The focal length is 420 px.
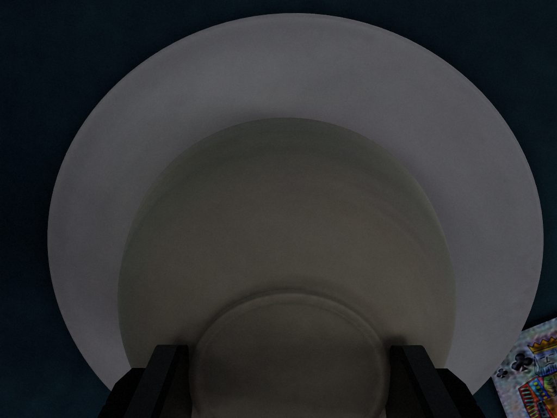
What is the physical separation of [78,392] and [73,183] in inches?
4.58

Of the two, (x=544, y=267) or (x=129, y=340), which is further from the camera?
(x=544, y=267)

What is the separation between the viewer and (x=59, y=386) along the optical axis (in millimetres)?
214

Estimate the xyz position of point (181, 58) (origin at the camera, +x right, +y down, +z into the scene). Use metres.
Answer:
(-0.035, -0.054, 0.152)

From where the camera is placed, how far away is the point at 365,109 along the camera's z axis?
16.2 cm

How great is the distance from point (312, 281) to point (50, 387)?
0.19 m

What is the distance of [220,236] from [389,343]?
0.158 feet

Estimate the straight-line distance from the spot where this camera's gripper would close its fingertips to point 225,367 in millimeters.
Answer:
16

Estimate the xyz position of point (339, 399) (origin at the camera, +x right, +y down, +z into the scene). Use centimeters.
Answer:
(1.5, 4.7, 10.5)

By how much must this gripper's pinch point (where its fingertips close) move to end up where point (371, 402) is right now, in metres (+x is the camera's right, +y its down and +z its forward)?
(0.020, 0.006, 0.005)

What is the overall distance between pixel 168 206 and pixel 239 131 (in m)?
0.03

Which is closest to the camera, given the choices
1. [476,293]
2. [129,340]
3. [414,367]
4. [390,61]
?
[414,367]

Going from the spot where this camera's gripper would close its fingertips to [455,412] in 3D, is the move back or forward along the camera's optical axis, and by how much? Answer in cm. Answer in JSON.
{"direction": "back", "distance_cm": 2.2}

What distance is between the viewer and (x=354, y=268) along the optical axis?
0.10m

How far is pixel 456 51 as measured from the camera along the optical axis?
166mm

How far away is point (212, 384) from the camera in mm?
103

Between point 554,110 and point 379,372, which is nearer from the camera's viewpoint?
point 379,372

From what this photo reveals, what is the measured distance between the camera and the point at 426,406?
0.08m

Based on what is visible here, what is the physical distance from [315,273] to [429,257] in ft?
0.11

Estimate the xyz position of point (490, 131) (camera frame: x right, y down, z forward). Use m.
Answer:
(0.080, -0.029, 0.159)

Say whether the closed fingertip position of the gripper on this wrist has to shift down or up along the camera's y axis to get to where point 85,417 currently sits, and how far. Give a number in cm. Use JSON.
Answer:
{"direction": "down", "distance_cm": 6.6}

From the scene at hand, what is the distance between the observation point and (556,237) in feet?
0.62

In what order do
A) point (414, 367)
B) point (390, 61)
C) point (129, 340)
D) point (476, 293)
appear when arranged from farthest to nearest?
point (476, 293), point (390, 61), point (129, 340), point (414, 367)

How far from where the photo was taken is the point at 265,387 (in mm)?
104

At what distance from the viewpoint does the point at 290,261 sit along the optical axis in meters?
0.10

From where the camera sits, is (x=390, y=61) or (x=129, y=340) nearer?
(x=129, y=340)
